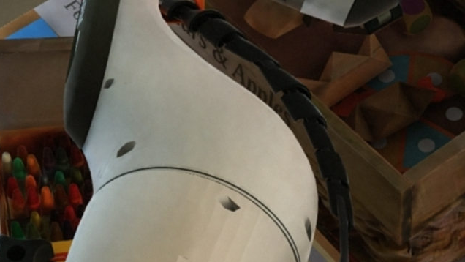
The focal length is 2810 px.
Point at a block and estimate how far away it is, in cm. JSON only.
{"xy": [372, 59], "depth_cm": 183.1}
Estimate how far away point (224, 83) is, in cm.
138.5
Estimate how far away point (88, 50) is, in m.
1.407
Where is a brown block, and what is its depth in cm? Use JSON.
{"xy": [388, 107], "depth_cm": 179.8}
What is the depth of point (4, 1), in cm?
192.2
